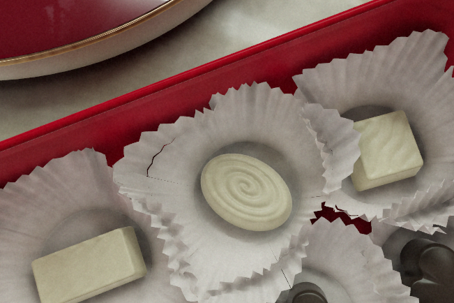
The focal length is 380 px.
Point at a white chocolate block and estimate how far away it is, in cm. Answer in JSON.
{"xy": [81, 262], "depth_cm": 13.5}
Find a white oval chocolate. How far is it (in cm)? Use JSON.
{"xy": [250, 200], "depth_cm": 14.0}
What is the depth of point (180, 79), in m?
0.104
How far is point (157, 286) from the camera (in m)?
0.141
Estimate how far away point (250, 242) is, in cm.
15.0
